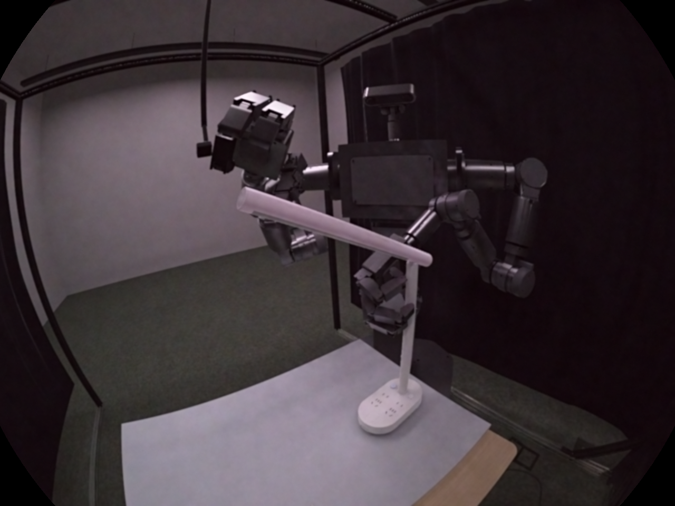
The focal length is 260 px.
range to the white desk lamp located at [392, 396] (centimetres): 53.8
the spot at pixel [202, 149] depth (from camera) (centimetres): 57.5
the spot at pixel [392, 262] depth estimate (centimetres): 50.0
